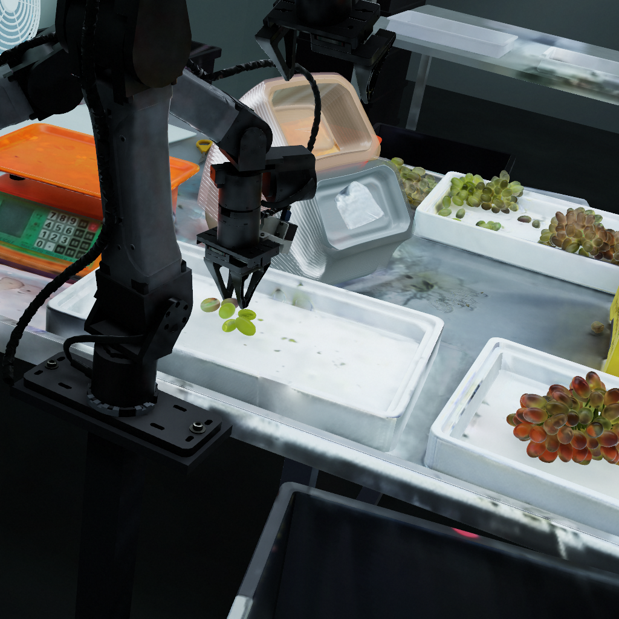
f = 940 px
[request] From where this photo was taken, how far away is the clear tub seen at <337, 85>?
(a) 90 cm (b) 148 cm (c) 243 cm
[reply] b
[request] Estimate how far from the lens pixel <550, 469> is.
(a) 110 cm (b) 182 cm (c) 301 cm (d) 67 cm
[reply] a
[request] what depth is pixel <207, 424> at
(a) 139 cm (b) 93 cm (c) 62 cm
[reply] b
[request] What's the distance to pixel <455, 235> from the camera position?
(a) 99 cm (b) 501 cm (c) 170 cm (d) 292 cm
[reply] c
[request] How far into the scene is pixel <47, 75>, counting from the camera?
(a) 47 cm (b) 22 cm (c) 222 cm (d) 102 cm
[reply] d
